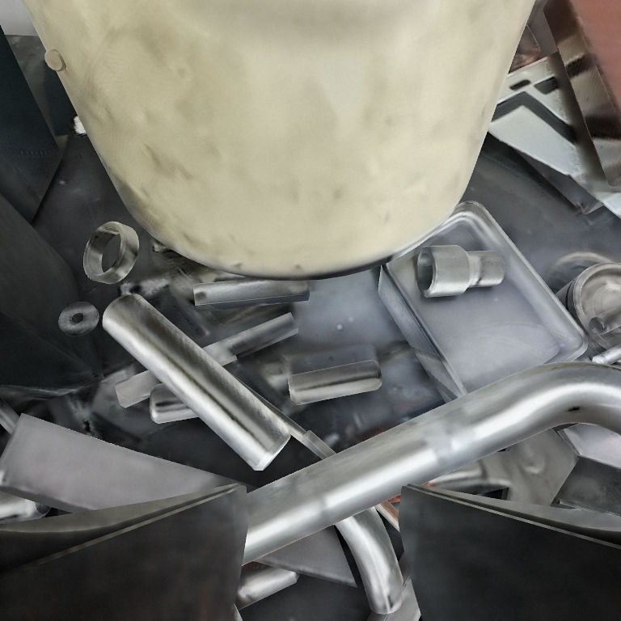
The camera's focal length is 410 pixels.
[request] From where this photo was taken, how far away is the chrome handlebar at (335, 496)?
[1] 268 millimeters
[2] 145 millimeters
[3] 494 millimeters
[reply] 2
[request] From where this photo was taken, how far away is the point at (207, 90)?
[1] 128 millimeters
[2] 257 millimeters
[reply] 1
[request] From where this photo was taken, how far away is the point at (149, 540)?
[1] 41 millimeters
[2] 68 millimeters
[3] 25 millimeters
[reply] 1
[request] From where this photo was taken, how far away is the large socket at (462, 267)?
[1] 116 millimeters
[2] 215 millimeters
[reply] 2
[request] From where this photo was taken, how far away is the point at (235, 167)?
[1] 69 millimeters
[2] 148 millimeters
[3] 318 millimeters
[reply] 2
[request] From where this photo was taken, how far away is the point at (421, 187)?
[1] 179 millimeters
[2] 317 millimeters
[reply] 1
